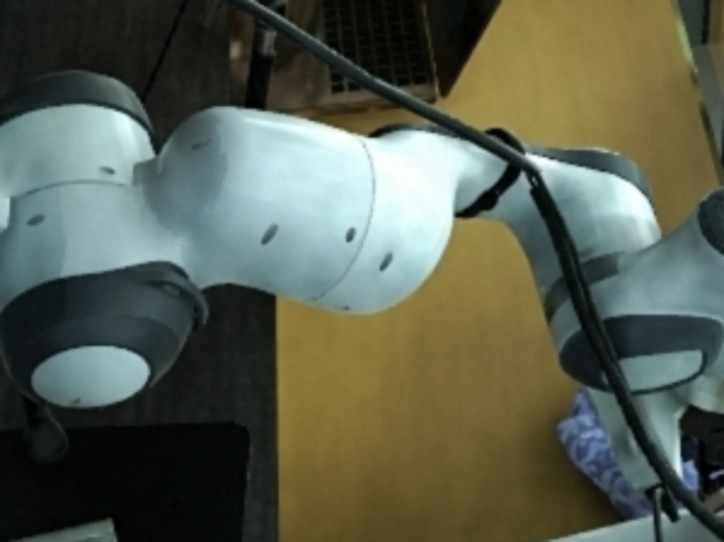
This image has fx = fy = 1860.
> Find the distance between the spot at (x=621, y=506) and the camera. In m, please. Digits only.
1.572
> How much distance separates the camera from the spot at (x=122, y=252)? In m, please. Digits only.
1.069
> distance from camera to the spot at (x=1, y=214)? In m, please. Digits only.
1.085
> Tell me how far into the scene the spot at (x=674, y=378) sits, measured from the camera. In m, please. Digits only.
1.288
